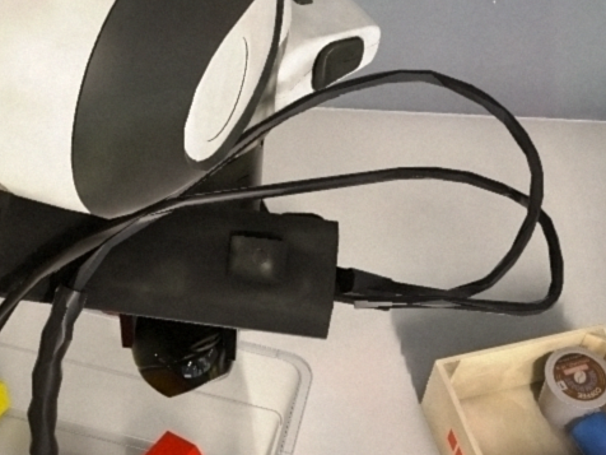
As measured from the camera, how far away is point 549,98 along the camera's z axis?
954 millimetres

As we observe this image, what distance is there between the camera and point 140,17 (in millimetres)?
274

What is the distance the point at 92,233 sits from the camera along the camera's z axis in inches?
15.05

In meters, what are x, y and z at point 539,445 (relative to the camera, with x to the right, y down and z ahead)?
(0.168, 0.155, 0.750)

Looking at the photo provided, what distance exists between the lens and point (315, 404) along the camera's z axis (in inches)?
30.03

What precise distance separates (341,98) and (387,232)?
0.146m

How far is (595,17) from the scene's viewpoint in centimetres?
88.4

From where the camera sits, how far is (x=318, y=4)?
0.452 meters

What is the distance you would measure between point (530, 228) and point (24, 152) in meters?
0.210

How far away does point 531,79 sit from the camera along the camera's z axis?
3.072 feet

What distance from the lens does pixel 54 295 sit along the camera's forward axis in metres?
0.397

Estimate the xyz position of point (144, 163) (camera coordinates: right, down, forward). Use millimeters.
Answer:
(-43, -17, 293)

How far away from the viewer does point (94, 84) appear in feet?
0.894

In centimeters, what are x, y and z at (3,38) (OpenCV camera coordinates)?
(-7.5, -4.7, 27.3)

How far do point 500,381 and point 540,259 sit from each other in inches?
5.56
